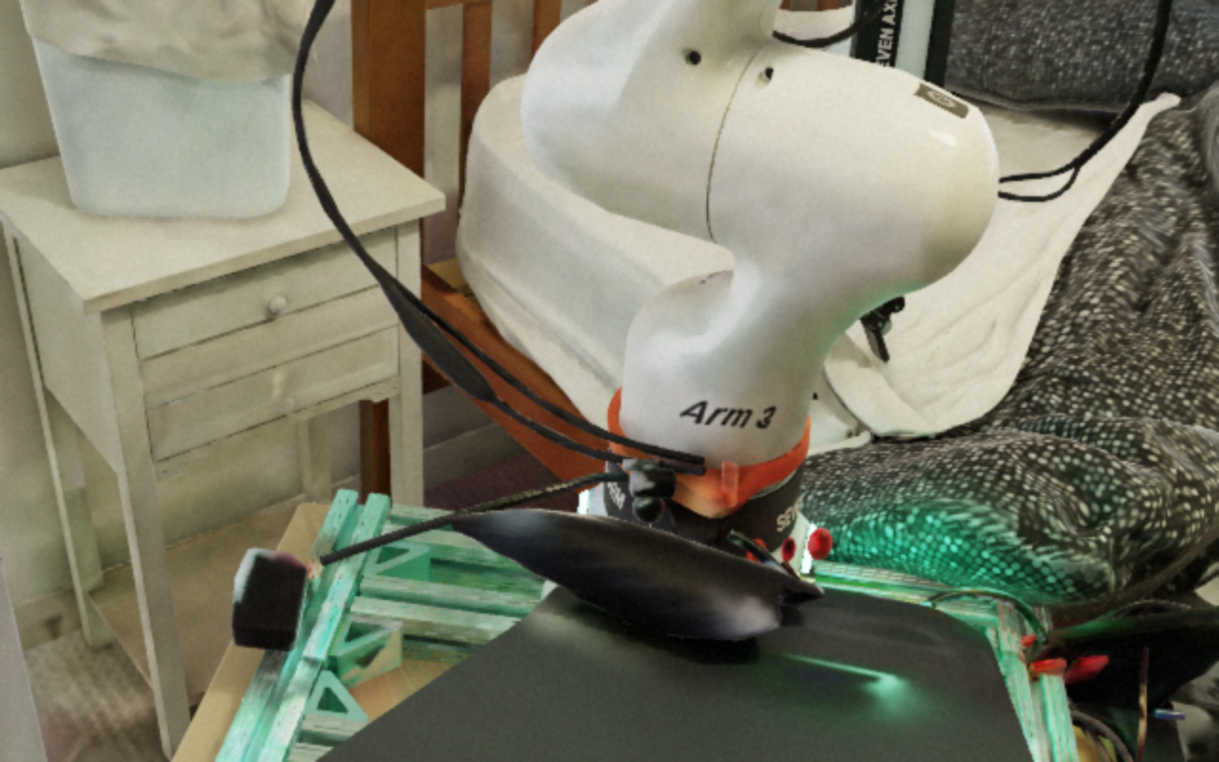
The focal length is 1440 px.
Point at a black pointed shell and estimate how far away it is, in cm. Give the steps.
Position in the image: (610, 568)
Endpoints: (461, 515), (780, 622)
Size in the image = sqrt((780 - 461)^2 + (622 - 515)^2) = 336 px
Physical size: about 16.6 cm
Distance from the camera = focal length * physical size / size in the image = 1440 * 16.6 / 336 = 71.1 cm
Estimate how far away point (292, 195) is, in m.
1.529
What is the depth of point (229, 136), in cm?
141.5
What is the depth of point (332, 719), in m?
0.850
